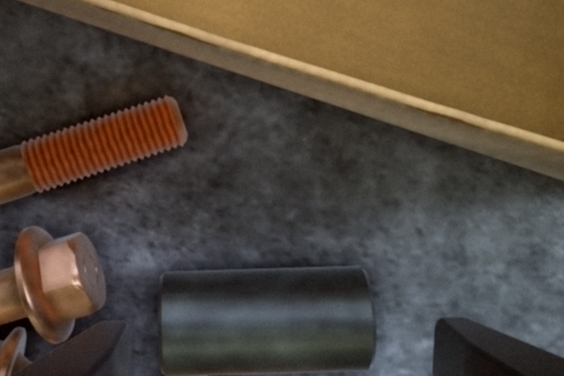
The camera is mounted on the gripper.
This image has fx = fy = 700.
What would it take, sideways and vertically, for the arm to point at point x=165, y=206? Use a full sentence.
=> The sideways and vertical offset from the gripper's axis to point x=165, y=206 is 1.9 centimeters left and 1.5 centimeters up.
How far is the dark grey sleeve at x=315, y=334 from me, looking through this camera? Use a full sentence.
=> The dark grey sleeve at x=315, y=334 appears at a camera distance of 11.5 centimeters.
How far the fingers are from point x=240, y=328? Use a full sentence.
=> The gap from the gripper tips to point x=240, y=328 is around 1.0 centimeters.
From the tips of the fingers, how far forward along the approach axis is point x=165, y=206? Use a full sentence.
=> The fingertips would come level with point x=165, y=206 after a forward move of 2.9 centimeters.
